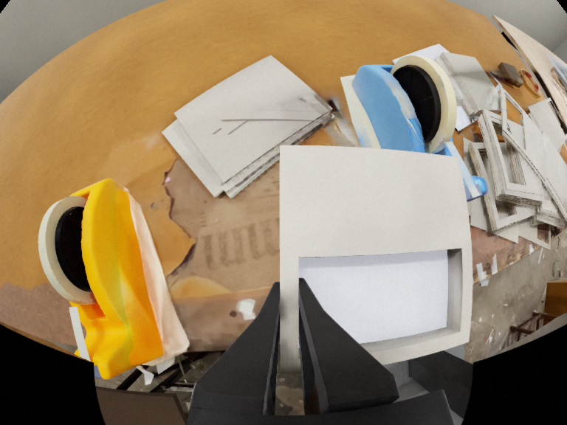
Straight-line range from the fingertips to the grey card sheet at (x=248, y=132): 184 mm.
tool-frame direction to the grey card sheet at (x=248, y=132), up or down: Up.
